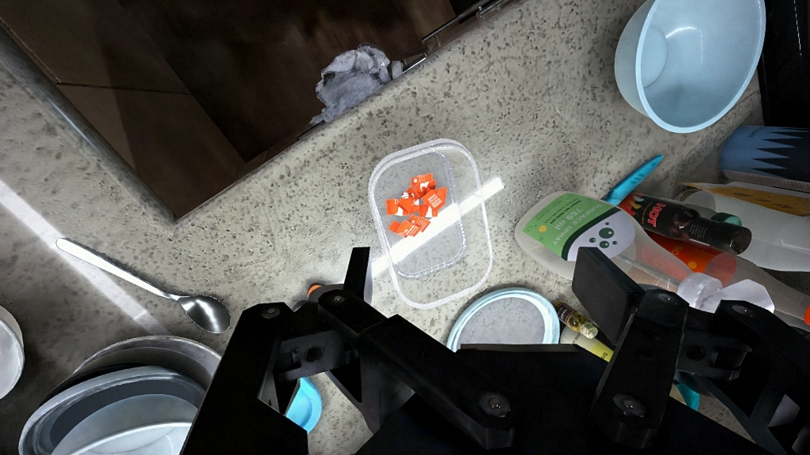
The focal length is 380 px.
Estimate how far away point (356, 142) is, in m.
0.438
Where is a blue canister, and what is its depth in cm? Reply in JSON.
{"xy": [777, 154], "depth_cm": 52.8}
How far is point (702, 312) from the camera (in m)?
0.118
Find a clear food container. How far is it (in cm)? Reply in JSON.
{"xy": [433, 267], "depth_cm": 51.3}
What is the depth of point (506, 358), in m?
0.096
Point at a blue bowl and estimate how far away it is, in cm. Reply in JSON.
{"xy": [690, 71], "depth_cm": 50.8}
